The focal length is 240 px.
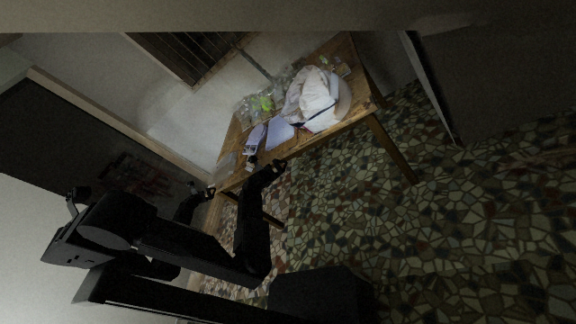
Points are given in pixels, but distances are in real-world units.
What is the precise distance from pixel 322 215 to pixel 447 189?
85.8 centimetres

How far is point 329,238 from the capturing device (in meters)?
1.71

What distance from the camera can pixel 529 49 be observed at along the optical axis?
39.79 inches

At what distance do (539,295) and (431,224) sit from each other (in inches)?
18.50

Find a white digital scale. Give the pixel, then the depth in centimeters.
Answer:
(256, 133), 159.5 centimeters

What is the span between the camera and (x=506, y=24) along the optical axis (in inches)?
37.29

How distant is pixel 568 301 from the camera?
2.917 ft

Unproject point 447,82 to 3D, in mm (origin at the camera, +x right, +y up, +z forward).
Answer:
(767, 382, 1144)

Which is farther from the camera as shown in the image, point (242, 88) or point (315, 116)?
point (242, 88)

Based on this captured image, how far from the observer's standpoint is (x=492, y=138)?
136.7cm

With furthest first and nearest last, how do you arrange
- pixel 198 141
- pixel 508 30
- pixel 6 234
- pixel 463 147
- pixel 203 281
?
1. pixel 198 141
2. pixel 203 281
3. pixel 6 234
4. pixel 463 147
5. pixel 508 30

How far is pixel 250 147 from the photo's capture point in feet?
5.17

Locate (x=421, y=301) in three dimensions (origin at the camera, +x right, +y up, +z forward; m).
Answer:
(0.658, -0.689, 1.174)

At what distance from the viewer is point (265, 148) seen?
4.865 feet

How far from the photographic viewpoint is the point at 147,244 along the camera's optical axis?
0.57 meters

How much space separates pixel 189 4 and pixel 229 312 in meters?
1.20

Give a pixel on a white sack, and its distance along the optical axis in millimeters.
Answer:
[312, 85], 1106 millimeters

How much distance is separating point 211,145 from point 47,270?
1.65 m

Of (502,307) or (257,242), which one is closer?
(257,242)

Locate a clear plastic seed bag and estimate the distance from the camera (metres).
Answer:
(277,96), 1.647 metres
